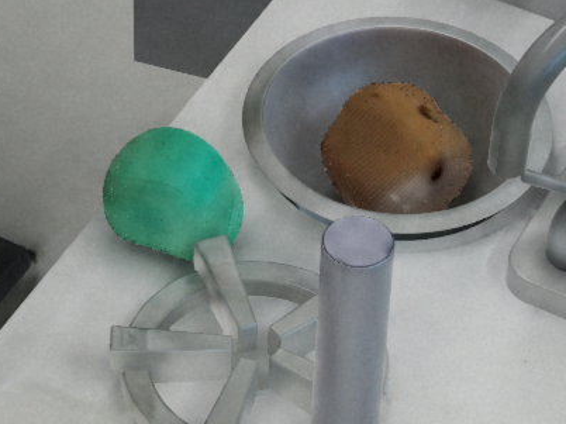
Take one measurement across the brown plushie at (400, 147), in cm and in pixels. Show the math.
Actual size ~ 8.0 cm
Edge pixels: (321, 147), (469, 147)
Apparent size = 469 - 321 = 148 px
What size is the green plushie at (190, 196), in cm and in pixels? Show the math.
Actual size ~ 7.3 cm
Edge pixels: (109, 167), (243, 216)
Apparent size = sqrt((243 - 109)**2 + (216 - 167)**2) = 143 px
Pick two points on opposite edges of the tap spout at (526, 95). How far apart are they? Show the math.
Actual size ~ 8.3 cm
Edge pixels: (496, 174), (555, 21)
Apparent size = sqrt((555 - 496)**2 + (174 - 21)**2) = 164 px
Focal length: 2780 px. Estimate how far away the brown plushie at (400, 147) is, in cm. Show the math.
Depth = focal length * actual size / apparent size = 2780 * 8.0 / 148 = 150.3 cm
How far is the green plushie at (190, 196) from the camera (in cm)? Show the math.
Depth = focal length * actual size / apparent size = 2780 * 7.3 / 143 = 141.9 cm
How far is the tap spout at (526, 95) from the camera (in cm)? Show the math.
Depth = focal length * actual size / apparent size = 2780 * 8.3 / 164 = 140.7 cm
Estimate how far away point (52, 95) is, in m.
2.165
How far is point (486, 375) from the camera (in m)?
1.373
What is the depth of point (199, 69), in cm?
207.4
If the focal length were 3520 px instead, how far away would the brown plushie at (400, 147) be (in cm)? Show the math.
Depth = focal length * actual size / apparent size = 3520 * 8.0 / 148 = 190.3 cm
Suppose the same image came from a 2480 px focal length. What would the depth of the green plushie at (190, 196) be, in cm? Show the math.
Depth = focal length * actual size / apparent size = 2480 * 7.3 / 143 = 126.6 cm
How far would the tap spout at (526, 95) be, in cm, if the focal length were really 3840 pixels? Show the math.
Depth = focal length * actual size / apparent size = 3840 * 8.3 / 164 = 194.3 cm
